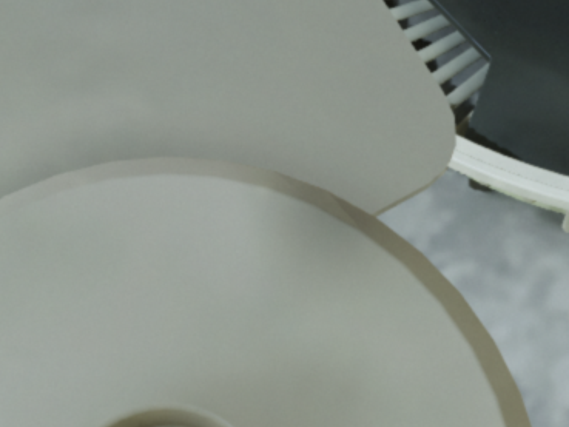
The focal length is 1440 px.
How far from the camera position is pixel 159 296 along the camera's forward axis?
88 mm

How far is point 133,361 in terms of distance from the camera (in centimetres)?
8.6

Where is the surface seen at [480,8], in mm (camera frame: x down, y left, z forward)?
(-50, -48, 359)

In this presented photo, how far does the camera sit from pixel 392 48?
120mm

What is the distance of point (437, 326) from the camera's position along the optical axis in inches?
3.45

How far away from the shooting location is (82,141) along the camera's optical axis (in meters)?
0.105

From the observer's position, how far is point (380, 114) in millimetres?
117

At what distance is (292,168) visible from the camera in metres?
0.111

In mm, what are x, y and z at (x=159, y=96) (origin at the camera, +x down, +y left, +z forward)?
(-9, 9, 110)

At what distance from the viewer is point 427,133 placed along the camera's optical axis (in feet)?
0.385

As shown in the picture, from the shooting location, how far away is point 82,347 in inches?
3.40
